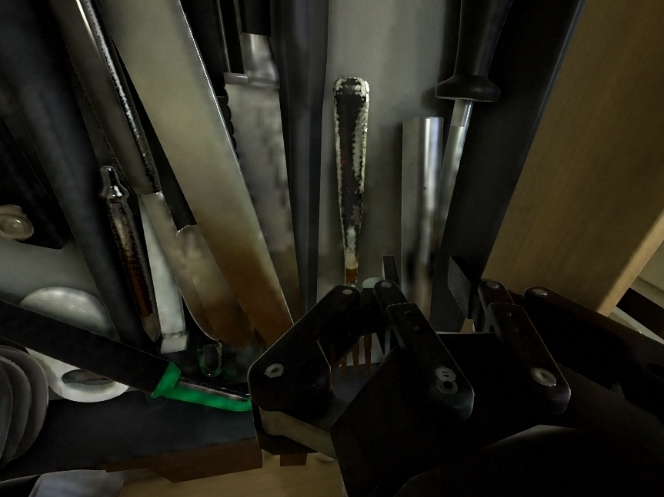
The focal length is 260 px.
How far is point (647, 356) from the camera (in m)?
0.080
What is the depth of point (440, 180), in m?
0.156
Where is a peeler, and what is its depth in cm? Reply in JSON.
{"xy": [85, 345], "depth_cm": 15.5}
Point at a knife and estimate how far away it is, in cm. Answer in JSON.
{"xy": [217, 208], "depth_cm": 13.3}
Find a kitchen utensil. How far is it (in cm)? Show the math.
Pixel: (416, 163)
Opposite edges: (401, 216), (437, 218)
Span in pixels = √((437 - 401)² + (218 - 216)²) = 36 px
Physical span ≈ 2.1 cm
Distance from the camera = focal length × physical span / span in pixels = 260 × 2.1 / 36 = 15.2 cm
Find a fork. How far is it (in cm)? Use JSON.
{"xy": [352, 117], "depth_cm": 14.4}
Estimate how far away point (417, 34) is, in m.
0.135
